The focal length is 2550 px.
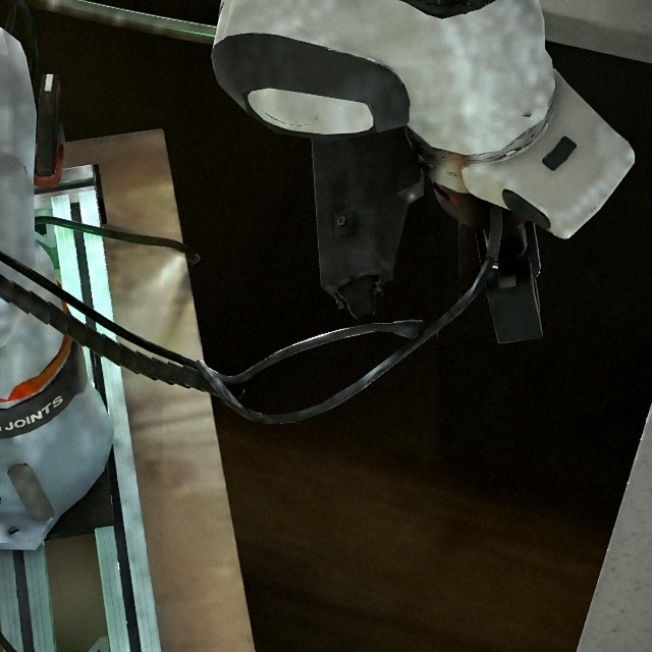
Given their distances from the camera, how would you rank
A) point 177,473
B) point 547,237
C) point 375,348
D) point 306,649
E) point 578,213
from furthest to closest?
point 306,649, point 375,348, point 547,237, point 177,473, point 578,213

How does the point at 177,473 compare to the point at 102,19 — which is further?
the point at 102,19

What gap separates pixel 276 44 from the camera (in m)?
1.33

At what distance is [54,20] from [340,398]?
0.90 meters

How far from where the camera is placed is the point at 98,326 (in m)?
2.01

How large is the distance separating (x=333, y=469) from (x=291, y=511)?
7.0 centimetres

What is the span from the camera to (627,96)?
207.1 cm

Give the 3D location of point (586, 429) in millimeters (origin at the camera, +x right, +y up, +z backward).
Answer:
(258, -102, -2527)

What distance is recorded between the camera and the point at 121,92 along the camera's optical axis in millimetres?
2283

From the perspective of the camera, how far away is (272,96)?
4.449ft

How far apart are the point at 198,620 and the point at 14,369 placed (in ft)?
0.87

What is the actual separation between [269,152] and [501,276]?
83.2 centimetres

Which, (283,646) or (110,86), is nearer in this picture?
(110,86)

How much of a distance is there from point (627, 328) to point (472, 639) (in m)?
0.50

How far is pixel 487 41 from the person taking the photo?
1303 mm

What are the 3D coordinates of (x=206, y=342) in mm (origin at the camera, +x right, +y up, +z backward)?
(-123, -17, -2622)

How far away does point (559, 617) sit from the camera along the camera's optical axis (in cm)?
271.7

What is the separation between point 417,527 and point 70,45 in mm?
783

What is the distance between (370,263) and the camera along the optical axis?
142.1cm

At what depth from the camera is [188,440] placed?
6.559 feet

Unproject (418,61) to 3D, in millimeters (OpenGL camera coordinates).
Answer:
(48, 137, -1319)

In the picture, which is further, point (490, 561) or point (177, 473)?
point (490, 561)

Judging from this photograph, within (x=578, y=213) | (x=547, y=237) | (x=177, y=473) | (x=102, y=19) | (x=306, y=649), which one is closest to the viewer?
(x=578, y=213)
